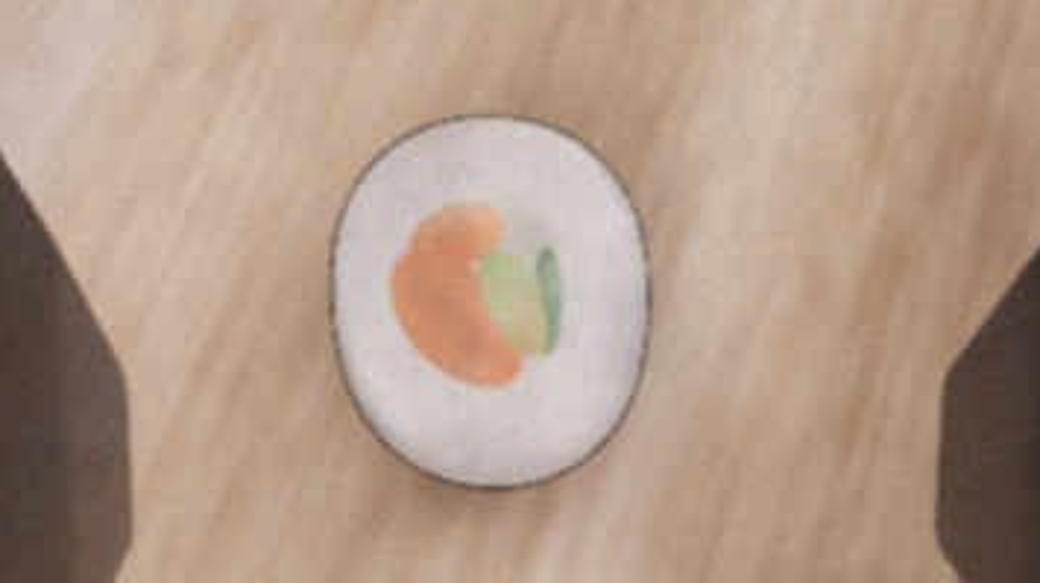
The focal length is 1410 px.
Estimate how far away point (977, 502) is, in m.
0.085
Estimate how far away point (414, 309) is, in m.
0.139
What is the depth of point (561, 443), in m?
0.139
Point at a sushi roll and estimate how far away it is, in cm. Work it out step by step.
Location: (514, 344)
Opposite edges: (490, 114), (490, 488)
Span in the image = 488 - 114 = 374 px
True span ≈ 3.7 cm
Distance = focal length × true span / span in the image = 1410 × 3.7 / 374 = 13.9 cm
